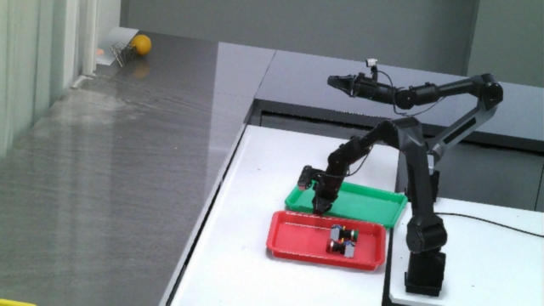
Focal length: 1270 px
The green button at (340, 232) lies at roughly 11.4 feet from the camera.
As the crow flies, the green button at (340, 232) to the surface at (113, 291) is 2.6 feet.
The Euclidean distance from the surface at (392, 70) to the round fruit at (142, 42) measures 3.0 feet.
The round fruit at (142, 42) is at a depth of 14.6 feet.
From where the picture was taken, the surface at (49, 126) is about 12.5 feet away.
